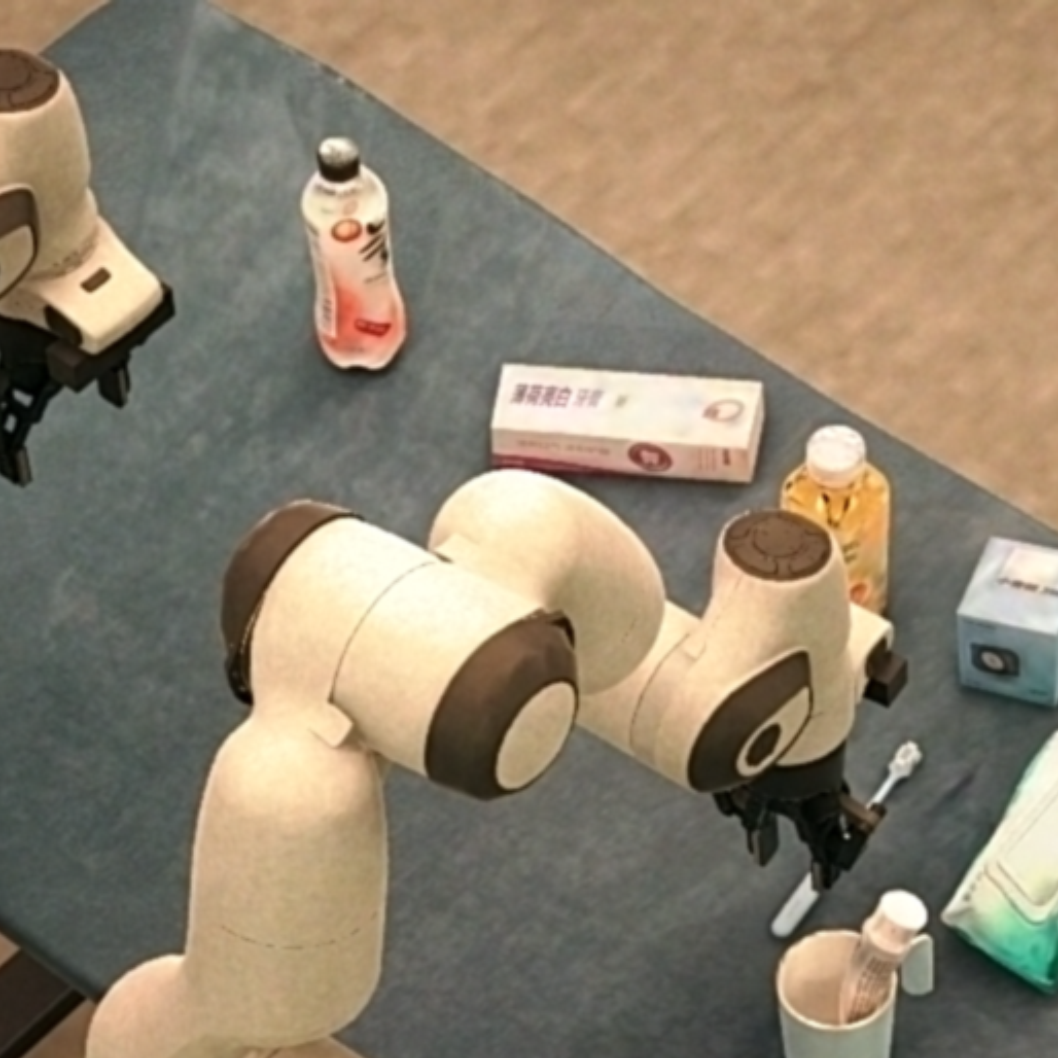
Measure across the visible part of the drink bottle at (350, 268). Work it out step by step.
True size ≈ 5.7 cm
Endpoints: (315, 274), (391, 263)
Size in pixels = √((391 − 315)² + (274 − 263)²) = 77 px
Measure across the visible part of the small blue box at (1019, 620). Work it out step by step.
True size ≈ 10.9 cm
Endpoints: (1001, 693), (1038, 545)
Size in pixels = √((1038 − 1001)² + (693 − 545)²) = 153 px
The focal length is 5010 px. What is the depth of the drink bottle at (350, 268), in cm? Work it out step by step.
Distance from the camera = focal length × true size / size in pixels = 5010 × 5.7 / 77 = 370.9 cm
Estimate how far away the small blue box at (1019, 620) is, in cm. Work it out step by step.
Distance from the camera = focal length × true size / size in pixels = 5010 × 10.9 / 153 = 356.9 cm
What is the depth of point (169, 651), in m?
3.617
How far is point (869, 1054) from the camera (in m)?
3.297
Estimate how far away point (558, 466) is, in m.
3.703
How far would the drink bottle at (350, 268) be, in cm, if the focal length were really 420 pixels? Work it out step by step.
Distance from the camera = focal length × true size / size in pixels = 420 × 5.7 / 77 = 31.1 cm
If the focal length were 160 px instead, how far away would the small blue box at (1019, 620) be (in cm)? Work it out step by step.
Distance from the camera = focal length × true size / size in pixels = 160 × 10.9 / 153 = 11.4 cm
